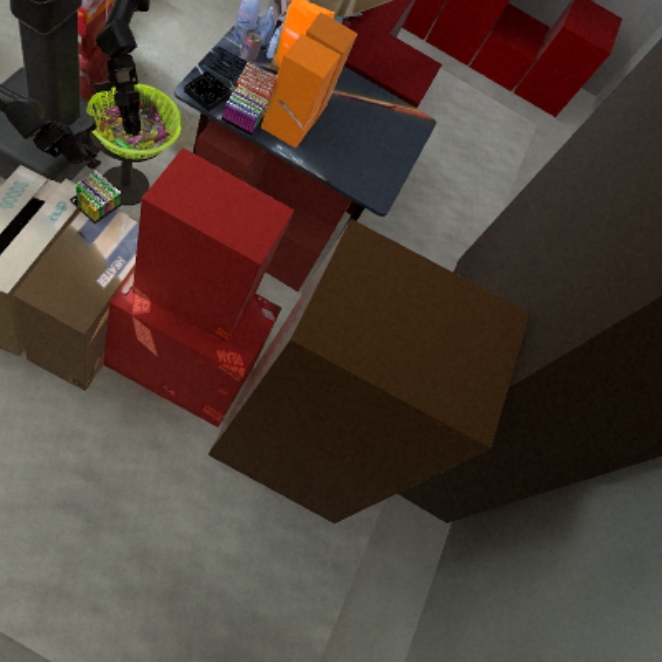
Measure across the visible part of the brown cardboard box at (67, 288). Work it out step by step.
Real size ≈ 26.8 cm
Edge pixels: (28, 276), (109, 302)
Apparent size = sqrt((109 - 28)^2 + (302 - 276)^2) = 85 px
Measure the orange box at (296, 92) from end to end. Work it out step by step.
Real size ≈ 35.2 cm
Edge pixels: (278, 138), (317, 42)
Apparent size = sqrt((317 - 278)^2 + (138 - 42)^2) = 104 px
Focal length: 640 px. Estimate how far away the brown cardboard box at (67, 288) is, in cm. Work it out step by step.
Distance from the camera = focal length * real size / apparent size = 640 * 26.8 / 85 = 201.8 cm
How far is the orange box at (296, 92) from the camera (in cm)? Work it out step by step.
Distance from the camera = focal length * real size / apparent size = 640 * 35.2 / 104 = 216.6 cm
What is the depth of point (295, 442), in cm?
202.8
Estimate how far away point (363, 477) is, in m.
2.023
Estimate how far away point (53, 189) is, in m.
2.248
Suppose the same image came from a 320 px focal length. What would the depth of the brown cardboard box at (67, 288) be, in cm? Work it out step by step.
Distance from the camera = focal length * real size / apparent size = 320 * 26.8 / 85 = 100.9 cm
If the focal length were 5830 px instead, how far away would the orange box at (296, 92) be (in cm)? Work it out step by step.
Distance from the camera = focal length * real size / apparent size = 5830 * 35.2 / 104 = 1973.2 cm
